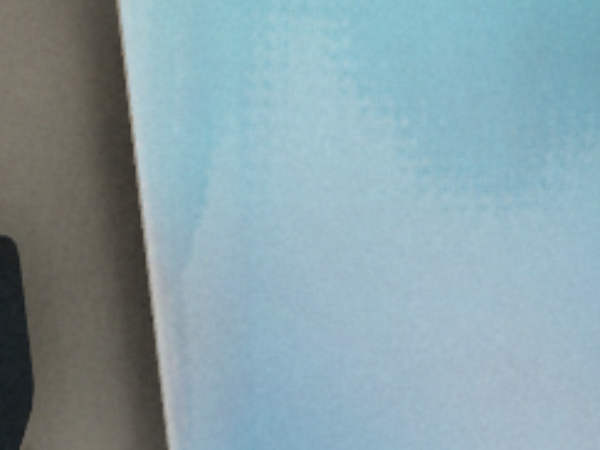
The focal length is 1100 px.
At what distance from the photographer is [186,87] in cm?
7.9

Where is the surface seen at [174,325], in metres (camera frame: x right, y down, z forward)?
(-0.010, 0.008, 0.091)

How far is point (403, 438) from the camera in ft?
0.311

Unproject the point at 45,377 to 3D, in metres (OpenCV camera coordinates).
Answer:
(-0.024, 0.014, 0.107)

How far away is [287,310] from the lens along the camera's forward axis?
8.8cm

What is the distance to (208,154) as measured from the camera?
0.268 feet

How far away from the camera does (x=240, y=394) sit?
9.3 centimetres

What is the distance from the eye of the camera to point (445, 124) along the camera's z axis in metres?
0.079

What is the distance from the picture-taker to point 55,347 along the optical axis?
4.13 inches

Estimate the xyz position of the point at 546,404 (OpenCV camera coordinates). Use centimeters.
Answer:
(2.1, 1.5, 9.2)

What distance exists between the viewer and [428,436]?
95 millimetres

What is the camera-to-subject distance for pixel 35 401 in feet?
0.356
